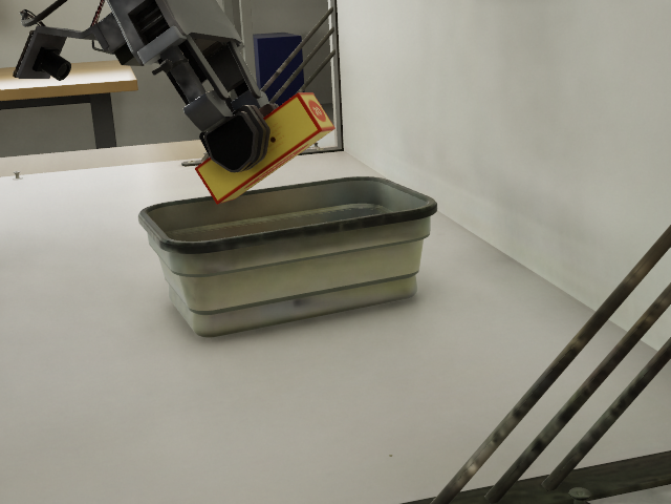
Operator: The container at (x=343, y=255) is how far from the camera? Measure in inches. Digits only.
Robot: 20.6
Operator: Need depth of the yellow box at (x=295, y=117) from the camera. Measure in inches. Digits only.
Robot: 20.3
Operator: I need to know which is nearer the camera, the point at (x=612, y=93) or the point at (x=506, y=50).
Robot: point at (x=612, y=93)
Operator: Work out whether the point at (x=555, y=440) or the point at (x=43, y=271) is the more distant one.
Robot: point at (x=43, y=271)
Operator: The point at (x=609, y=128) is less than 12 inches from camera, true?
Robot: no
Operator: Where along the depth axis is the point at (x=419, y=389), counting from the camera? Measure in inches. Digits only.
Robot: 17.2
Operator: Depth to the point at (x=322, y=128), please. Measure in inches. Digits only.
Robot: 20.3
